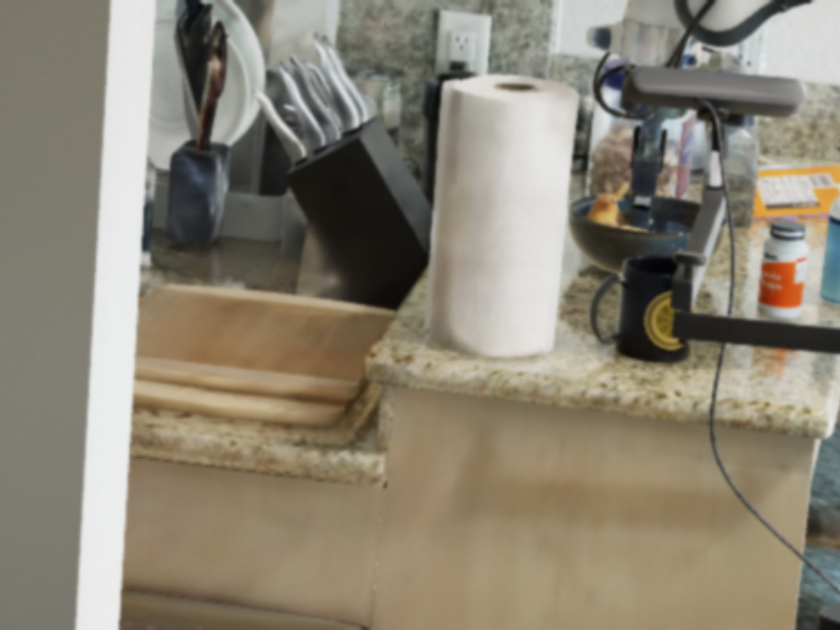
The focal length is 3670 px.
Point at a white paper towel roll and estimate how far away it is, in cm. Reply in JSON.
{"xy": [499, 191], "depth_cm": 387.3}
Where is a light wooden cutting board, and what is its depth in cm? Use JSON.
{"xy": [296, 410], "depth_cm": 400.6}
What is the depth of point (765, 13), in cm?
379.9
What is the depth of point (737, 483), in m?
3.904
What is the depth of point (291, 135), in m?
4.461
